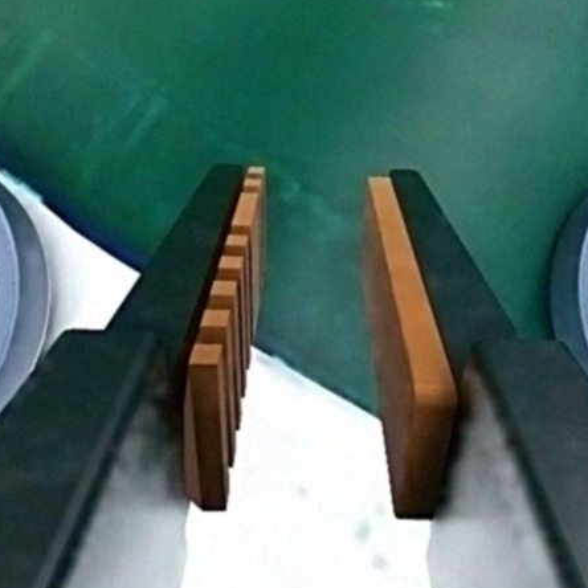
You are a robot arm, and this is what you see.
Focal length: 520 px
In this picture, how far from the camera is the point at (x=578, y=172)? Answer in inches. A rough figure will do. 4 inches
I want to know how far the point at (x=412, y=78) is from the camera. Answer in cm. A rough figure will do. 11 centimetres
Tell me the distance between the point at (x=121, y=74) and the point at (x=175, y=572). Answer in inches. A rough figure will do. 4 inches
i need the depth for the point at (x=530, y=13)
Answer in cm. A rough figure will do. 11 centimetres
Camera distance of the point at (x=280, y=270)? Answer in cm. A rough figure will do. 10 centimetres
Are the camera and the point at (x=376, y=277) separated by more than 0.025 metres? Yes
